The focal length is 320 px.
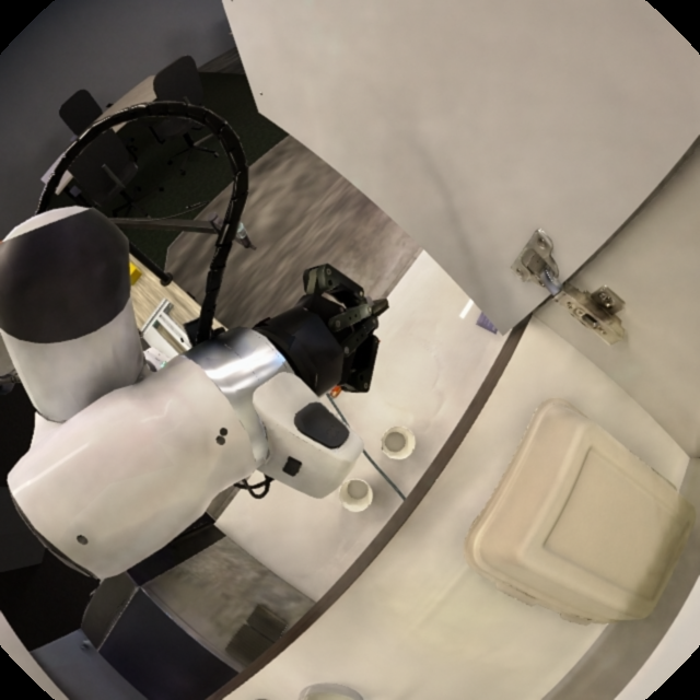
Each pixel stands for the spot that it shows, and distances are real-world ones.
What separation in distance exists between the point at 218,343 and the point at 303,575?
92.5cm

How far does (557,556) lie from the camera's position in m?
0.147

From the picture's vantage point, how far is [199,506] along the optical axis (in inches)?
5.28

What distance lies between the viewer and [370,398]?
924 mm

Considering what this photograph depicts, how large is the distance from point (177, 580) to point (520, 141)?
0.885 m

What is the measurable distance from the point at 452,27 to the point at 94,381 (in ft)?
1.003

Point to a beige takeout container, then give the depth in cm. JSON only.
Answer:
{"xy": [558, 485], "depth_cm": 16.3}

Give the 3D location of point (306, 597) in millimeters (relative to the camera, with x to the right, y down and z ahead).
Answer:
(-132, 758, 752)

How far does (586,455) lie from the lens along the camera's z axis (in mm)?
168

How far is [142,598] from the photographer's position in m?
0.391

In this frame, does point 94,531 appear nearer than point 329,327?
Yes

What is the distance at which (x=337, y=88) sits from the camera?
260 mm

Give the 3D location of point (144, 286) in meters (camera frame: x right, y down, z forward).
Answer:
(-0.840, -0.262, 1.087)

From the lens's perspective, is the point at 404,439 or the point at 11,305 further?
the point at 404,439

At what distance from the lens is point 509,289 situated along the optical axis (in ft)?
0.885

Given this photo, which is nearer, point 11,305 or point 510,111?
point 11,305

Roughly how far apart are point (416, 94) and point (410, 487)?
2.947ft

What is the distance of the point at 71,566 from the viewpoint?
0.261 ft
